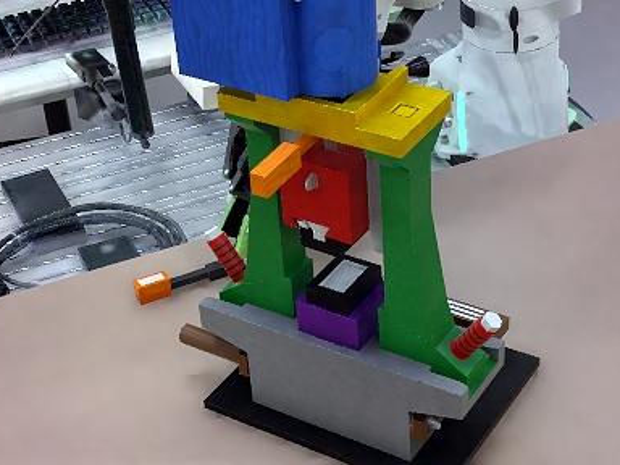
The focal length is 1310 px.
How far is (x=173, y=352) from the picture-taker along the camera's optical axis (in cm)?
109.9

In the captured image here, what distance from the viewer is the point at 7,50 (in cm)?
173.3

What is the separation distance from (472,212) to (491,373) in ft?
1.085

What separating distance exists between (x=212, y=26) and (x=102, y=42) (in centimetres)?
96.6

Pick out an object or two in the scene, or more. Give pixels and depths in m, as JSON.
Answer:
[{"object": "orange black toy", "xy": [149, 293], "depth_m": 1.152}, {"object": "column", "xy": [431, 328], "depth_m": 0.910}, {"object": "grey base block", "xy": [338, 417], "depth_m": 0.981}, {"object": "yellow bridge block", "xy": [367, 128], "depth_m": 0.823}, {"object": "purple notched block", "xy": [351, 305], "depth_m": 0.931}]

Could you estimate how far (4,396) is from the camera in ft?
3.501

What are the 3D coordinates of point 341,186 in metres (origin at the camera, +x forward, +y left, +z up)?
(0.864, -0.021, 0.030)

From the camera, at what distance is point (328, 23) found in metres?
0.803

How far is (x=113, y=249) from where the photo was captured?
146.4 centimetres

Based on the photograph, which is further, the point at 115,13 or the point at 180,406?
the point at 115,13

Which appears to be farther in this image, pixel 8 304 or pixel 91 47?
pixel 91 47

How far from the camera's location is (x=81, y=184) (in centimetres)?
161.8

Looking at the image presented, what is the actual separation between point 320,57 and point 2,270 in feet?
2.505

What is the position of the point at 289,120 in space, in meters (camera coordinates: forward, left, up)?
(0.851, 0.013, 0.073)

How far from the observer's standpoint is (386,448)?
3.179 ft

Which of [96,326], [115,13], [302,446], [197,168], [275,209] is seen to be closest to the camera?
[275,209]

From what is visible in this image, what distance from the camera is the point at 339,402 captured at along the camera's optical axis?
38.25 inches

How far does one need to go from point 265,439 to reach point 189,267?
0.803 ft
